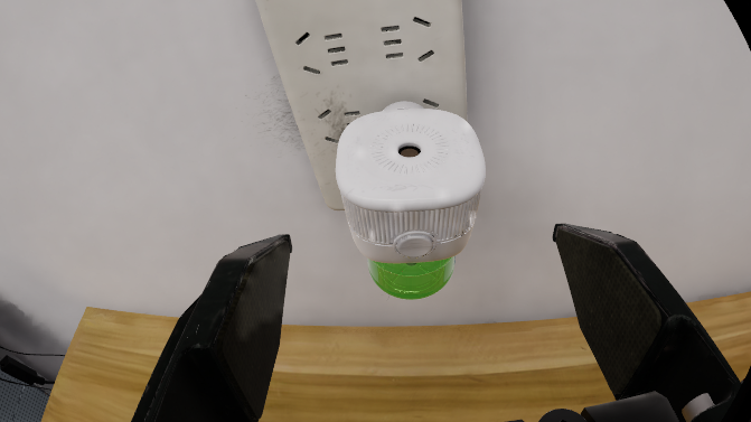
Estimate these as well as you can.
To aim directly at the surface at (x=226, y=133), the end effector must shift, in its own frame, down.
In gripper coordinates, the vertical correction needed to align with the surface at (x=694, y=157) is 1.4 centimeters down.
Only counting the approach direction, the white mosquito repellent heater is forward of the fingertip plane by 2.1 centimeters.
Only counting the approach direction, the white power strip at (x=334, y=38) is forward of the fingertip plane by 8.3 centimeters.
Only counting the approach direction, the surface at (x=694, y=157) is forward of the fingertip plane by 11.8 centimeters.
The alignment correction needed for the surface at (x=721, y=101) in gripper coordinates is 21.8 centimeters right and 3.4 centimeters up.
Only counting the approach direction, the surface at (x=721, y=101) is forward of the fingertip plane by 10.5 centimeters.
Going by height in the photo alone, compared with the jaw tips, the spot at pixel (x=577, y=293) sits lower.
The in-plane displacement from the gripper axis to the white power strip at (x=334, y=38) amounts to 3.3 centimeters left and 4.9 centimeters up.
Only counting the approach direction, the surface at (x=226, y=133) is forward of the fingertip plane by 13.8 centimeters.
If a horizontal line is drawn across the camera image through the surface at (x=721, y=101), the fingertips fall below it.
